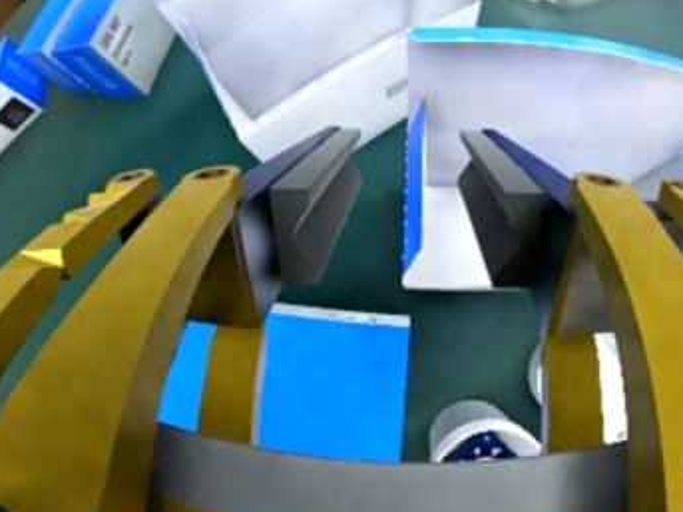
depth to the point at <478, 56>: 12 cm
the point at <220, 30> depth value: 22 cm
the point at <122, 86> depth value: 35 cm
